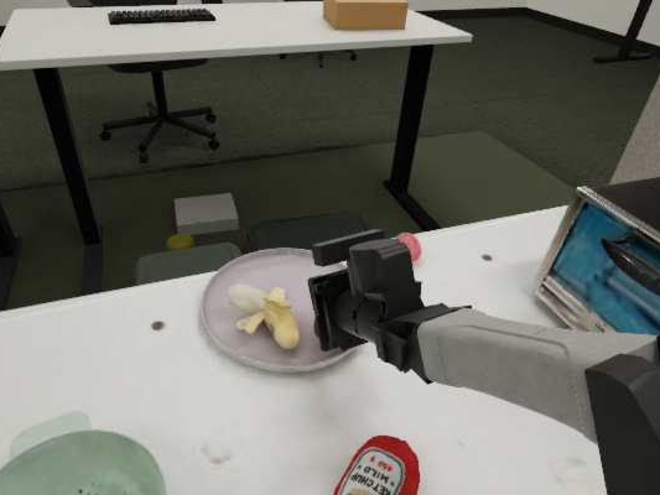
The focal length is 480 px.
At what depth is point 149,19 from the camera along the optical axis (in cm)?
163.6

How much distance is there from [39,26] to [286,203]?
1.100m

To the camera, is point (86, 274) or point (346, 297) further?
point (86, 274)

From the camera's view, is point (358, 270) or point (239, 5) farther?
point (239, 5)

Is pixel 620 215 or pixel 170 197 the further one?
pixel 170 197

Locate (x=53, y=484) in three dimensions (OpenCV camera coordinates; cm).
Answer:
(-28.6, 24.6, 48.7)

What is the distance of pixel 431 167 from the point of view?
8.202 feet

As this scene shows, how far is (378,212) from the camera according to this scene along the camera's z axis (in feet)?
6.958

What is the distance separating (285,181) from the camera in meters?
2.292

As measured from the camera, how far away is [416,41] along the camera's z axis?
1672mm

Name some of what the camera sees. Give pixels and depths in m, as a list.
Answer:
- peeled toy banana [238, 296]: 0.694 m
- black keyboard [206, 15]: 1.702 m

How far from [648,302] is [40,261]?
180.9 cm

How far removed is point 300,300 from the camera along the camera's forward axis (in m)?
0.787

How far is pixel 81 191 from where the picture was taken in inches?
64.03

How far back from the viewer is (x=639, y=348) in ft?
0.959

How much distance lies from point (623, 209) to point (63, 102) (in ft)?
4.970

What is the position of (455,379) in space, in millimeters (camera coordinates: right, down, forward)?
(106, 112, 415)

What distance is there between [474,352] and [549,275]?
471mm
